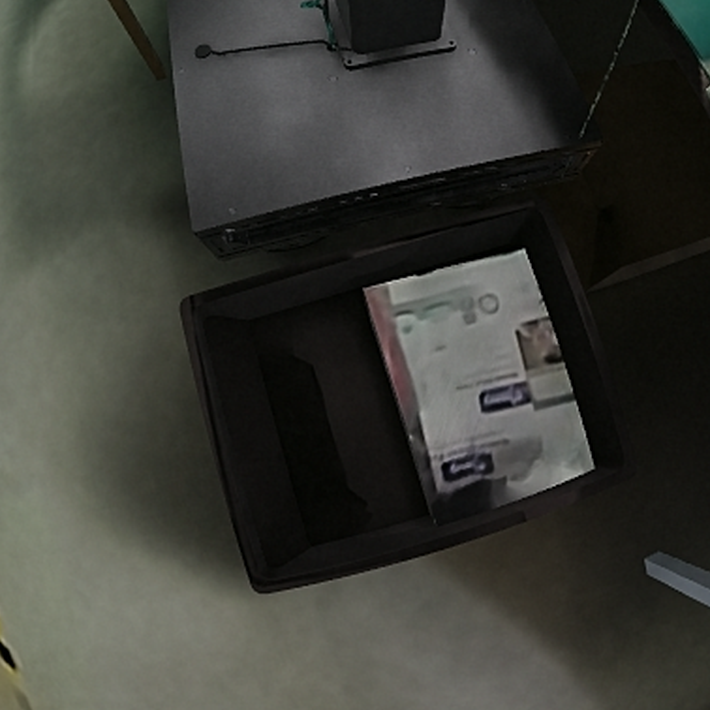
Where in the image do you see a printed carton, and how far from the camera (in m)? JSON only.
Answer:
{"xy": [513, 444], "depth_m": 0.686}

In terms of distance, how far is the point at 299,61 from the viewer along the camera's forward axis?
0.704m

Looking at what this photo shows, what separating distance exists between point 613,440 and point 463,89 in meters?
0.534

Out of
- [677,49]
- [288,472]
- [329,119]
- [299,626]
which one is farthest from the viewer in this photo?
[299,626]

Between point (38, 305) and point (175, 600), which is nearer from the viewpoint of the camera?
point (175, 600)

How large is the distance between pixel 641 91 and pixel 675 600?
111.0cm

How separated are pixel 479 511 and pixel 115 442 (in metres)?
0.785

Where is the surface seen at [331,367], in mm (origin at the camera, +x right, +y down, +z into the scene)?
(-35, 18, 786)

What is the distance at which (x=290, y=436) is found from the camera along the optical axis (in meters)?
0.776

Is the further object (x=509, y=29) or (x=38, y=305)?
(x=38, y=305)

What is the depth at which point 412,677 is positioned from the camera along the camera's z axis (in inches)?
38.69

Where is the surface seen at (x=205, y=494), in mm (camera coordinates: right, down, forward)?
(-305, 294, 1046)

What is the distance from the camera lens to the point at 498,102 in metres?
0.683

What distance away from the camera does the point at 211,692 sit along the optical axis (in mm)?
990

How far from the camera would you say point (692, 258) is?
106.5 cm

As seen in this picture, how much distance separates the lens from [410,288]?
717 mm

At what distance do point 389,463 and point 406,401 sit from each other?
4.69 inches

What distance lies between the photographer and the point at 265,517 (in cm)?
69.4
